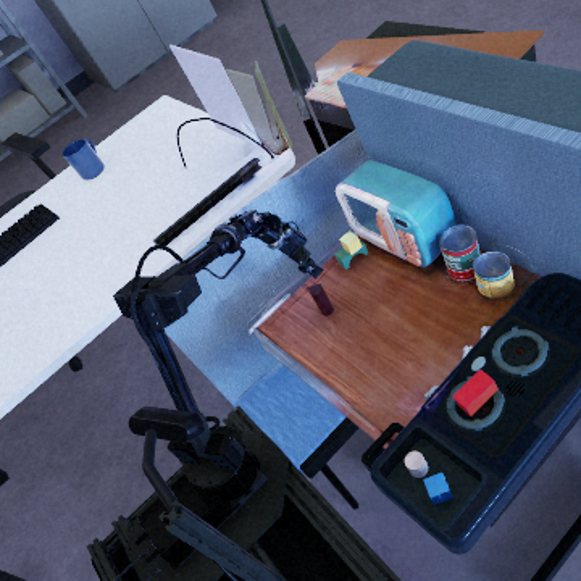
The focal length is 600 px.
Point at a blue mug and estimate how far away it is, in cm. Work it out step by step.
Position in the image: (79, 158)
Edges: (71, 142), (99, 175)
Size in the image = sqrt((99 - 71)^2 + (175 - 142)^2) = 43 px
True size: about 12.7 cm
Distance from the camera = focal length * true size / size in the image = 600 * 12.7 / 43 = 177.2 cm
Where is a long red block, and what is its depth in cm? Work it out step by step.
Position in the image: (470, 402)
Edges: (460, 408), (490, 377)
Size in the image = sqrt((490 - 460)^2 + (408 - 377)^2) = 43 px
True size: about 6.3 cm
Distance from the camera = focal length * true size / size in the image = 600 * 6.3 / 43 = 87.9 cm
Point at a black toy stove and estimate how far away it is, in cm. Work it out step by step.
Position in the image: (546, 359)
Edges: (461, 361), (556, 440)
Size in the image = sqrt((556 - 461)^2 + (440 - 361)^2) = 124 px
True size: about 18.2 cm
Distance from the camera = focal length * true size / size in the image = 600 * 18.2 / 124 = 88.1 cm
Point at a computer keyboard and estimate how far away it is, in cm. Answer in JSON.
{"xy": [23, 231], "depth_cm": 169.6}
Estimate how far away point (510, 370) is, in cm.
92.2
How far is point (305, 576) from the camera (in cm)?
90.4
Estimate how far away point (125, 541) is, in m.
0.998
